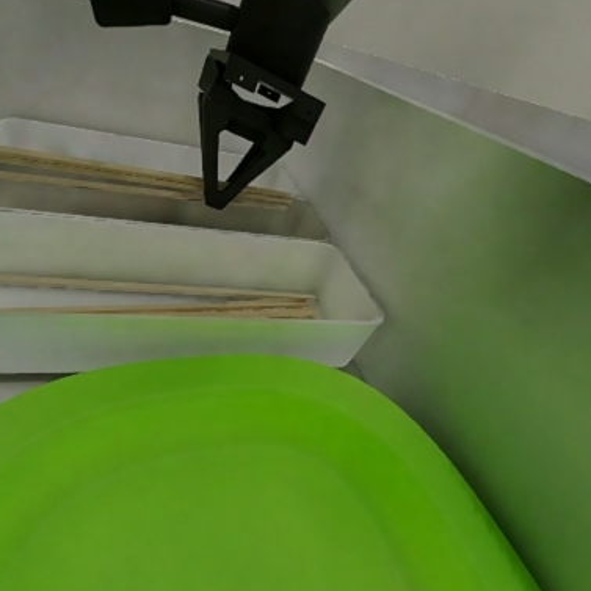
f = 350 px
- how far is pixel <486, 278> from the wooden chopstick at <155, 182> in real life
- I get 22.4cm.
- please estimate depth for pixel <188, 467>
- Approximately 15.4cm.
- Please compare the wooden chopstick at <155, 182> and pixel <486, 278> and say which is nearer to the camera.
- It's pixel <486, 278>.
- How much distance separates the camera from pixel <72, 7>?
- Estimated at 29.3cm.
- I'm trying to figure out if pixel <271, 44> or pixel <2, 203> is closer to the camera. Which?
- Pixel <271, 44>, by the look of it.
